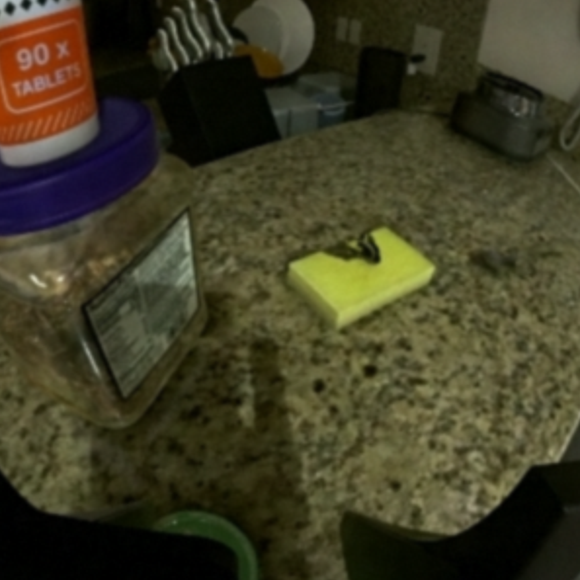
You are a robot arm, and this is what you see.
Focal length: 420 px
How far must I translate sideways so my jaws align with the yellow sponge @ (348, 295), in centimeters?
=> For the yellow sponge @ (348, 295): 7.1 centimeters to the right.
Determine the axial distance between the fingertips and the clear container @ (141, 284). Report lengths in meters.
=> Something like 0.094 meters.
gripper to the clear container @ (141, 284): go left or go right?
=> Left, judging by the image.
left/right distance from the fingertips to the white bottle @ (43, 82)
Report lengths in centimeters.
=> I'd say 7.9 centimeters to the left.
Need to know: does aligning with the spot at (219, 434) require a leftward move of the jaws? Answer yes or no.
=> yes
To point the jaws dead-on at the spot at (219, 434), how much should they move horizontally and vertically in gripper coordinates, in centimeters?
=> To line the gripper up with the spot at (219, 434) in its own frame, it should move 2.3 centimeters to the left and 4.2 centimeters down.
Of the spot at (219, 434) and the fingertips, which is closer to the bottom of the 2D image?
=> The fingertips are closer to the bottom edge than the spot at (219, 434).
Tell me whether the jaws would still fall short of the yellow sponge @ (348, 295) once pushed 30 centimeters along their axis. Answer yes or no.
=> no
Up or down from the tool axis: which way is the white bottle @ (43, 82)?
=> To aim directly at the white bottle @ (43, 82), the end effector must shift, in its own frame, up.
